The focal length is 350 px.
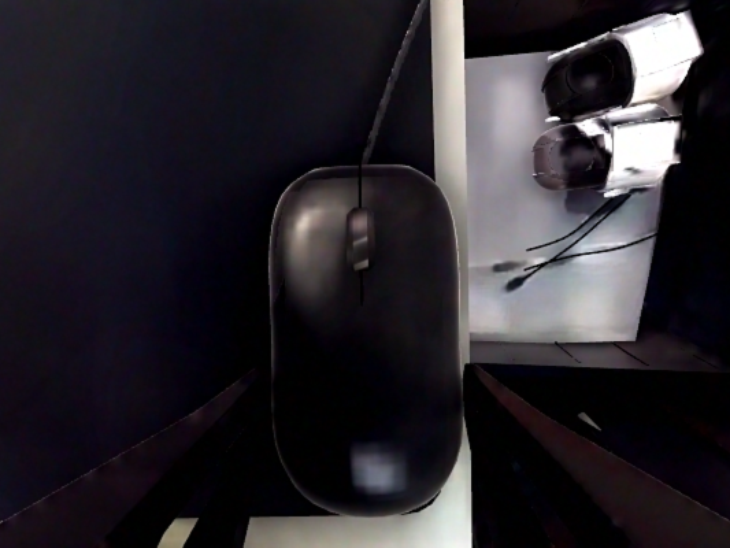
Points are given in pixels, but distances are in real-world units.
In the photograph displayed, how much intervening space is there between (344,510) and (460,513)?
0.060 m

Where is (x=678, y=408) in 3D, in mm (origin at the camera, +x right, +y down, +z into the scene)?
(527, 227, 596)

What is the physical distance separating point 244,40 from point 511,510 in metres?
0.152

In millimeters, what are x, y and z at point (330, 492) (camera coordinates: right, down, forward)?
(-9, 59, 93)

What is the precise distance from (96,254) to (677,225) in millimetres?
972

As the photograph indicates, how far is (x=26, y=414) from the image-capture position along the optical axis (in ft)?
0.424

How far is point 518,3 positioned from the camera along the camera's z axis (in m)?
0.585

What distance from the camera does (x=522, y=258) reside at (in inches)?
27.46

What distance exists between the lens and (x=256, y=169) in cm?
11.3

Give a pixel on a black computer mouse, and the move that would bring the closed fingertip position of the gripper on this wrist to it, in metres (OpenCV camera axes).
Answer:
(400,371), offset (0.008, -0.010, -0.031)

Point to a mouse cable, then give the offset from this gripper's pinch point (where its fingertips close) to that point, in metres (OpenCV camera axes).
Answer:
[375,123], offset (0.003, -0.079, -0.011)

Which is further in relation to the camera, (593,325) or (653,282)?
(653,282)

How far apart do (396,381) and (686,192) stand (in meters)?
0.916

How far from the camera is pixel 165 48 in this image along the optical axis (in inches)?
4.25

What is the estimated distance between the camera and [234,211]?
115mm

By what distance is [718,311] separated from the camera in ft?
2.150

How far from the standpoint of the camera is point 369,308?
3.30 inches

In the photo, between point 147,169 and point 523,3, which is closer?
point 147,169

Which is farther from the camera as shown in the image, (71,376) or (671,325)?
(671,325)
